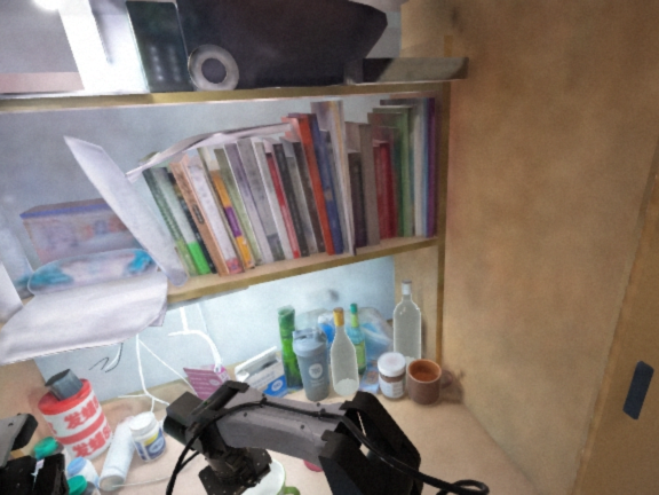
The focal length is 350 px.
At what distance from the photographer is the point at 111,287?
74.6 centimetres

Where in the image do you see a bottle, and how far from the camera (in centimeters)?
[340,370], 97.0 centimeters

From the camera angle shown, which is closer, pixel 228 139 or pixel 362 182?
pixel 228 139

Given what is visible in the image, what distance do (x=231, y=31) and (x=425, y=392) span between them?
35.91 inches

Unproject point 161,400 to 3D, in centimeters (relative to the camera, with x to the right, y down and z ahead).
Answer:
(-44.5, 41.5, 100.7)

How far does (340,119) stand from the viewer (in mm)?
678

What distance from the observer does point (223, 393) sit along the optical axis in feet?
1.69

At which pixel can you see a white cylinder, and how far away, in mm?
[118, 460], 868 mm

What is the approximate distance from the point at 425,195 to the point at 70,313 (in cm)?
72.7

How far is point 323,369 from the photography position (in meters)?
0.97

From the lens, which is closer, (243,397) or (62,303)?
(243,397)

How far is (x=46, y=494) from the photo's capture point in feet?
1.53

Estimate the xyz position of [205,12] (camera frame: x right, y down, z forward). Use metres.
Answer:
(-0.195, -0.379, 0.590)

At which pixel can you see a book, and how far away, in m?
[171, 221], 0.723 m

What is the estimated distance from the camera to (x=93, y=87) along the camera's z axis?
64.5 centimetres

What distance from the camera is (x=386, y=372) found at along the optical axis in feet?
3.08

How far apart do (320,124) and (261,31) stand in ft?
0.79

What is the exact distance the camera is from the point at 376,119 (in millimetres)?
883

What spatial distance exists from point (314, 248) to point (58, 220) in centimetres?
53.9

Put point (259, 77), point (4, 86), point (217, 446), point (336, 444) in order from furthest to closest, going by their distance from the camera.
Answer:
point (4, 86), point (259, 77), point (217, 446), point (336, 444)
